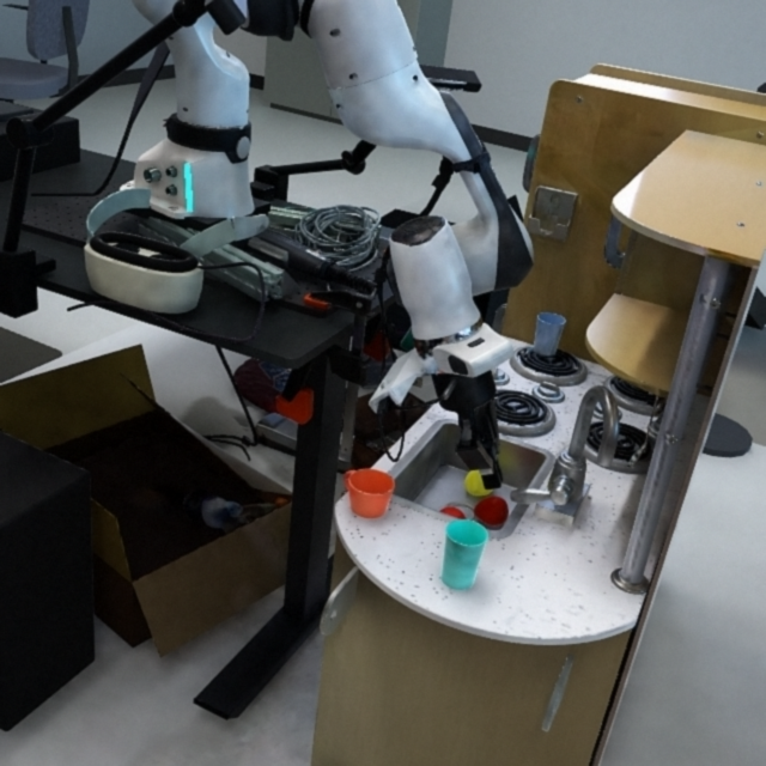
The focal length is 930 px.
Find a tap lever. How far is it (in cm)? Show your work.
Pixel: (561, 492)
Opposite edges: (511, 491), (573, 491)
Size in the image = 573 - 511 = 62 px
Actual size ≈ 7.8 cm
Distance from the camera = focal length * actual size / size in the image = 930 * 7.8 / 62 = 117.0 cm
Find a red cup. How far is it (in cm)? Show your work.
Pixel: (371, 487)
Opposite edges: (349, 493), (392, 493)
Size in the image = 392 - 349 = 43 px
Actual size ≈ 5.3 cm
Distance from the camera = focal length * actual size / size in the image = 930 * 5.3 / 43 = 114.6 cm
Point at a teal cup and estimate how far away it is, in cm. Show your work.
Pixel: (473, 539)
Opposite edges: (449, 587), (470, 520)
Size in the image = sqrt((470 - 449)^2 + (587 - 520)^2) = 70 px
Actual size ≈ 7.8 cm
Distance from the camera = focal length * actual size / size in the image = 930 * 7.8 / 70 = 103.6 cm
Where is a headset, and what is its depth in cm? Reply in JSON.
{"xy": [154, 277], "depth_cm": 125.3}
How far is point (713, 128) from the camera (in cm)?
143.5
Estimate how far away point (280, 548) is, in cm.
184.2
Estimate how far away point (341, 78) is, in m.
1.057
